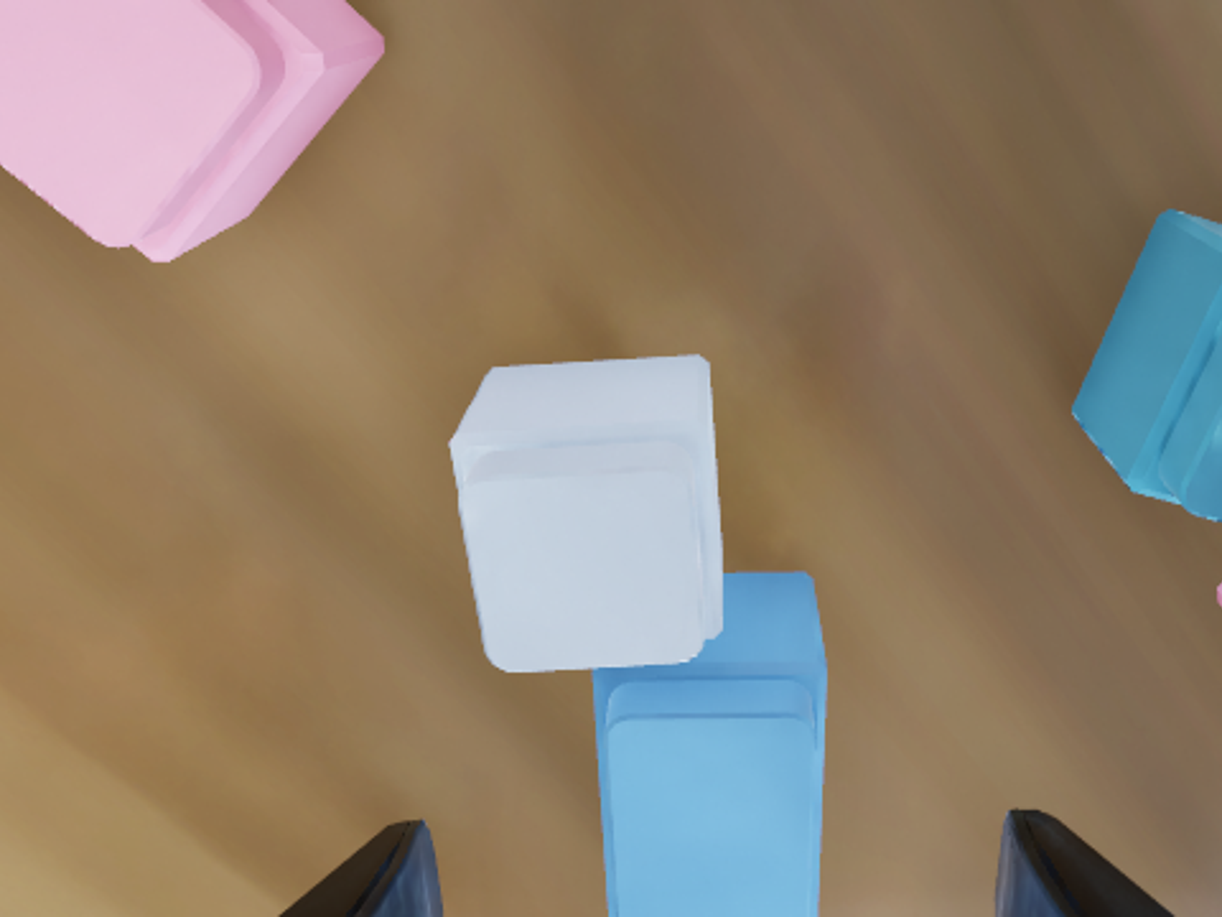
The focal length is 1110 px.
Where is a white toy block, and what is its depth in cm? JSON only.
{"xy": [594, 439], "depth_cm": 8.5}
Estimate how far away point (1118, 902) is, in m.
0.079
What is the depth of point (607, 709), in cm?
9.5
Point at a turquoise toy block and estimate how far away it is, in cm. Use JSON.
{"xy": [1182, 368], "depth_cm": 8.4}
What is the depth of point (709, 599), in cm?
9.1
